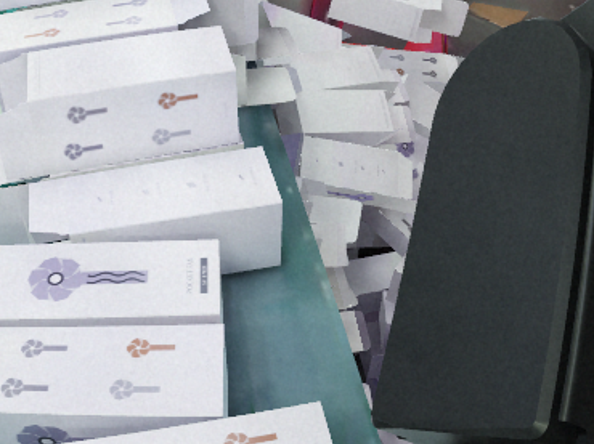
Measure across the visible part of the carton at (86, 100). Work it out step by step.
True size ≈ 10.4 cm
Endpoints: (76, 45), (98, 166)
Apparent size = √((98 - 76)² + (166 - 45)²) = 123 px
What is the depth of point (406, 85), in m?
1.393
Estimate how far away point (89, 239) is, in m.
0.599
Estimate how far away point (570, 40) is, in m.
0.273
